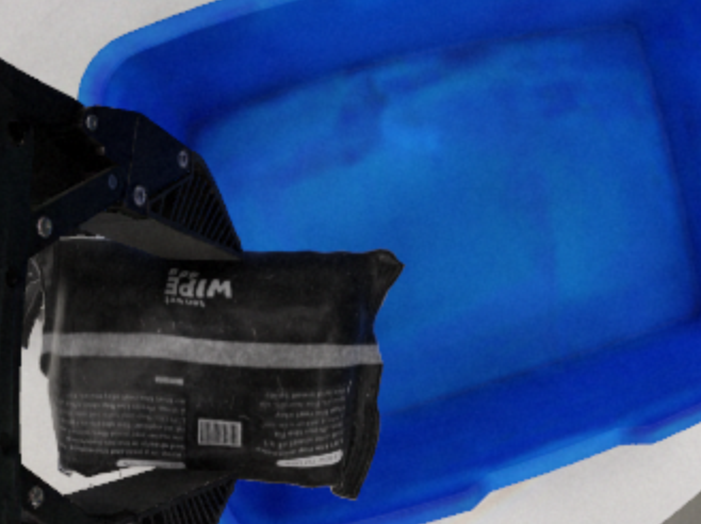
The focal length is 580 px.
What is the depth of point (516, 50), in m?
0.294
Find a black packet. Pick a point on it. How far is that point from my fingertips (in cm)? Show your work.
Where the fingertips would meet: at (216, 364), depth: about 19.4 cm
Black packet: at (263, 382), depth: about 17.4 cm
Ahead = object depth - fingertip depth = 17.4 - 19.4 = -2.0 cm
Right of the fingertips: about 2.2 cm
Down from the fingertips: about 0.3 cm
Straight-line distance = sqrt(ahead^2 + right^2 + down^2) = sqrt((-2.0)^2 + 2.2^2 + 0.3^2) = 3.0 cm
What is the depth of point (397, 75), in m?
0.289
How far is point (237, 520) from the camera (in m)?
0.235
